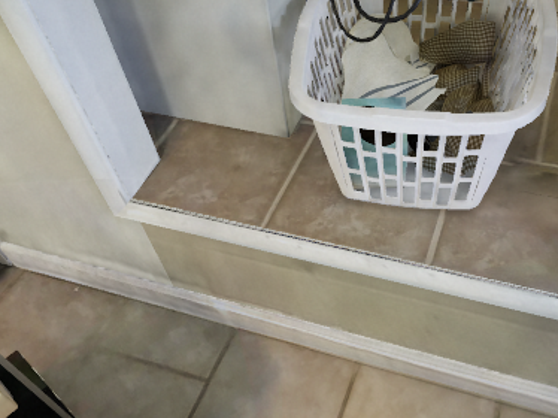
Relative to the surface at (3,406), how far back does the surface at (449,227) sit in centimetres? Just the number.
50.4

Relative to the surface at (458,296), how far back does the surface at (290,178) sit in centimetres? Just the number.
18.8

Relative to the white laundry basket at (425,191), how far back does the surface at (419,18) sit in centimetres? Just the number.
22.2

